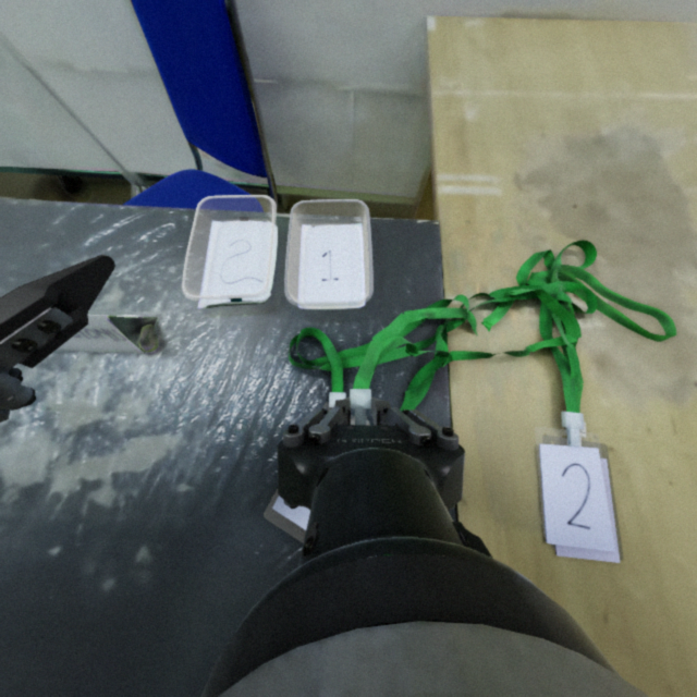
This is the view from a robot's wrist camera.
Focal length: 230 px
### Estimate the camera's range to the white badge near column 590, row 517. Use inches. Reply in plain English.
In camera coordinates, the white badge near column 590, row 517 has a depth of 10.0 in.

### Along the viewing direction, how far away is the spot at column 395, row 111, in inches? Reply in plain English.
The spot at column 395, row 111 is at a depth of 28.0 in.

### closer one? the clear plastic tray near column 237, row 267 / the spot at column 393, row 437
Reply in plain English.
Between the clear plastic tray near column 237, row 267 and the spot at column 393, row 437, the one more in the foreground is the spot at column 393, row 437.

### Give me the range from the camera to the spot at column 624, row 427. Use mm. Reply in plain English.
The spot at column 624, row 427 appears at a camera distance of 286 mm.

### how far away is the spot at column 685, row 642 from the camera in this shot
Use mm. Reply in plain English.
Along the camera's viewing axis, the spot at column 685, row 642 is 230 mm out.

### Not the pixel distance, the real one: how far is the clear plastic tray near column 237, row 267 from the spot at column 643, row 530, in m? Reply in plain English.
The distance separating the clear plastic tray near column 237, row 267 and the spot at column 643, row 530 is roughly 0.604 m.

